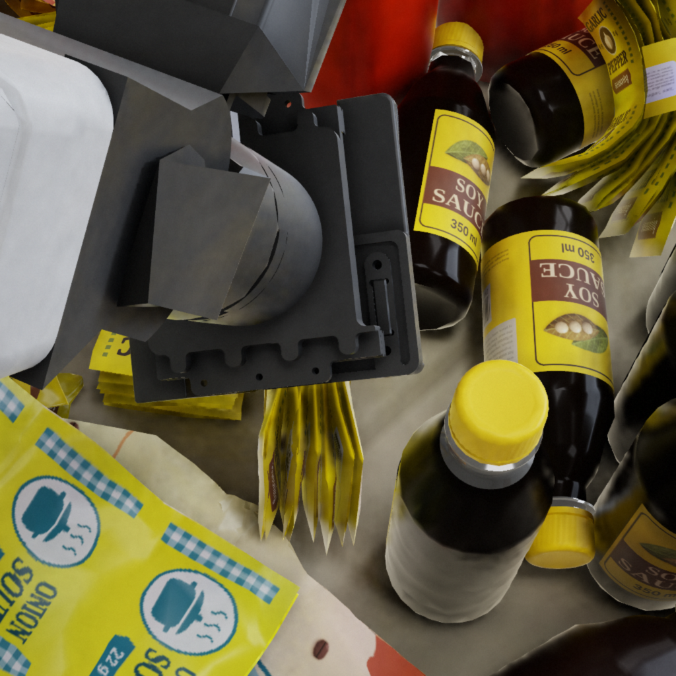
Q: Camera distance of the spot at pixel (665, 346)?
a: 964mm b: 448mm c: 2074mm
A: b
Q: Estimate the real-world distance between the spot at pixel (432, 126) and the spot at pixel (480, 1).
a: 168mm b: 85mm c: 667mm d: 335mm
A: b
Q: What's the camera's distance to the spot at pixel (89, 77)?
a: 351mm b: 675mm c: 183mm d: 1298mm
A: c
